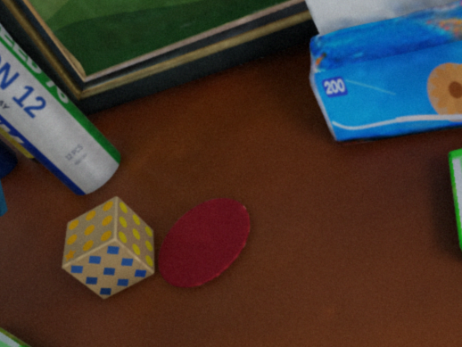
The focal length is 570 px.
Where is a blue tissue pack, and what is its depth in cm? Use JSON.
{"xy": [456, 55], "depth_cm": 40.0}
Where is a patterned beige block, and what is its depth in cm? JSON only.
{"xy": [122, 251], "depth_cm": 47.1}
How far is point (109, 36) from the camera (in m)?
0.675
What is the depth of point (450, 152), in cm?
39.9
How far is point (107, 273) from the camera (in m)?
0.484
